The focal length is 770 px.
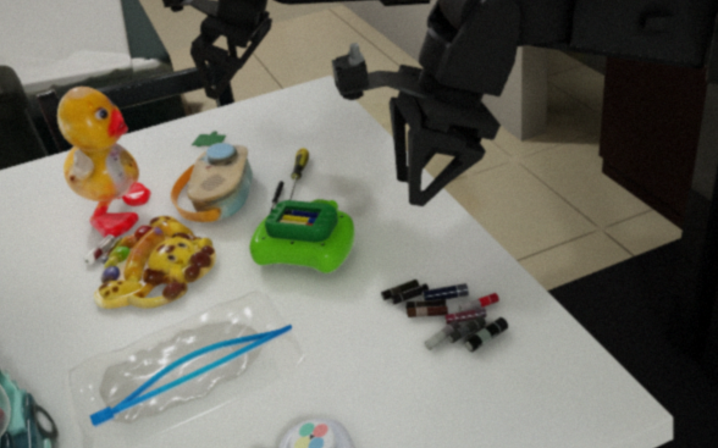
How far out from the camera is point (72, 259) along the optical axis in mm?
986

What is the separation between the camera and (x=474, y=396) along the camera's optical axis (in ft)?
2.385

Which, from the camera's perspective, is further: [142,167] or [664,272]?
[664,272]

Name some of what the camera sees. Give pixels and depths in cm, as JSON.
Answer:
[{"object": "yellow duck toy", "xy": [103, 125], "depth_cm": 97.0}, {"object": "thick black battery", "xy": [498, 325], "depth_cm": 78.0}, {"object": "yellow lion toy", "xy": [136, 265], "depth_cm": 90.9}, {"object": "green frog toy", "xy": [318, 249], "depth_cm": 87.7}, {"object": "clear plastic bag", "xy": [235, 344], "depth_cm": 70.7}]

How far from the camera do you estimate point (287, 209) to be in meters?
0.921

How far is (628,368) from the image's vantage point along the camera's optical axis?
143.7 cm

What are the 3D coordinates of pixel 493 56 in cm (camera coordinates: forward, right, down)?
(60.9, 10.7, -13.3)

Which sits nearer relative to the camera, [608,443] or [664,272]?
[608,443]

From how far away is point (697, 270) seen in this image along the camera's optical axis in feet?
4.360

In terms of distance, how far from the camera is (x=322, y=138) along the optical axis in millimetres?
1165

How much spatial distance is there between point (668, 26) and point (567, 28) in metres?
0.081

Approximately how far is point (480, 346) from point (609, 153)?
169.8 centimetres

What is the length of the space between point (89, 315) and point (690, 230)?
981 millimetres

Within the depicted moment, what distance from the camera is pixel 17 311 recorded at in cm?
91.2

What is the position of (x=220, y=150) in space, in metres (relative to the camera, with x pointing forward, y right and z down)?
(1.065, -0.193, -0.102)

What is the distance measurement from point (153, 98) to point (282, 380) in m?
0.734

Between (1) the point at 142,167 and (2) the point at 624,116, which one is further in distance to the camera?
(2) the point at 624,116

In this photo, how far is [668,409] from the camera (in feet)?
4.430
